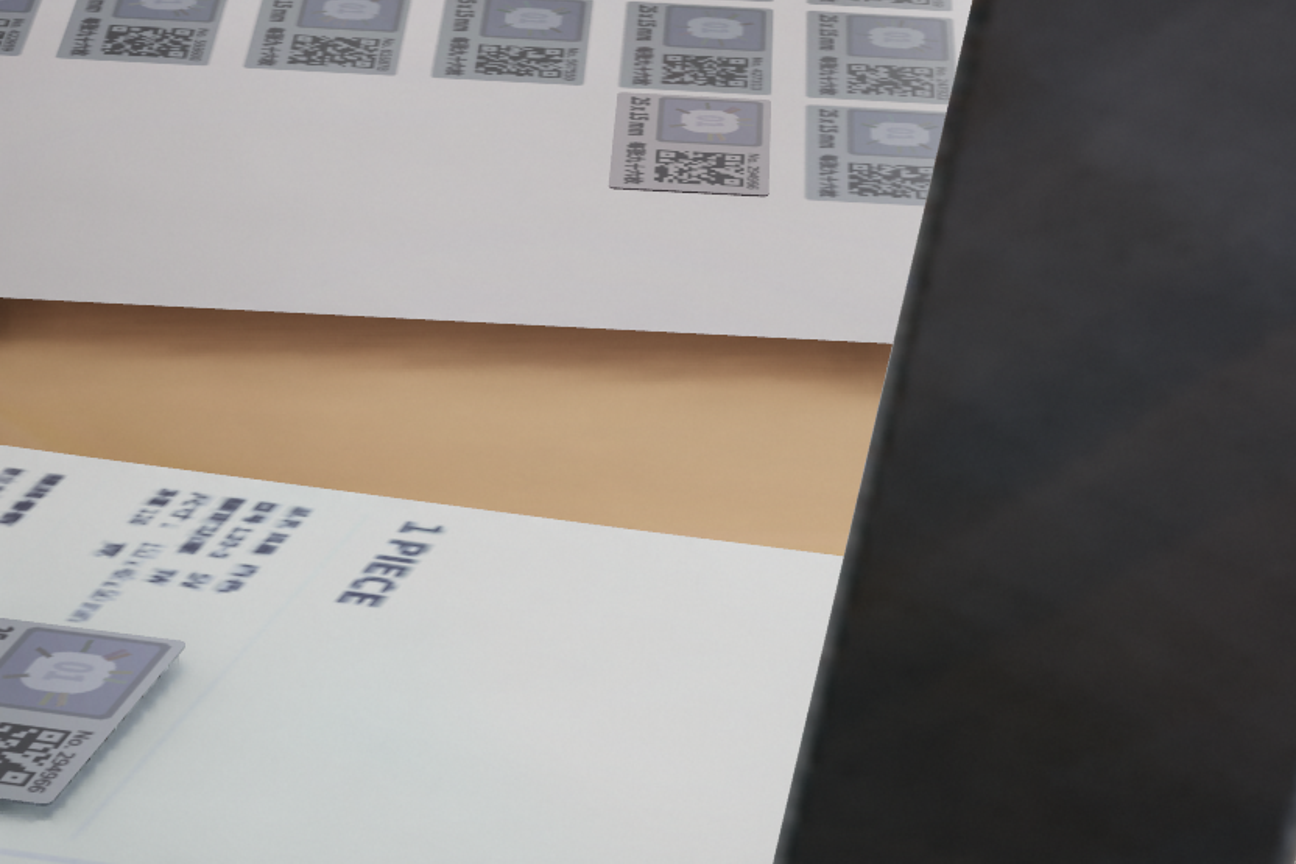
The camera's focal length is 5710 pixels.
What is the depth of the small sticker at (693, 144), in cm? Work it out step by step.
Actual size ≈ 1.5 cm
Edges: (612, 140), (769, 148)
Size in pixels = √((769 − 612)² + (148 − 140)²) = 157 px
Distance = focal length × actual size ÷ size in pixels = 5710 × 1.5 ÷ 157 = 54.6 cm
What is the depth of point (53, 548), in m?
0.39
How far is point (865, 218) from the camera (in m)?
0.52
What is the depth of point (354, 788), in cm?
35.7
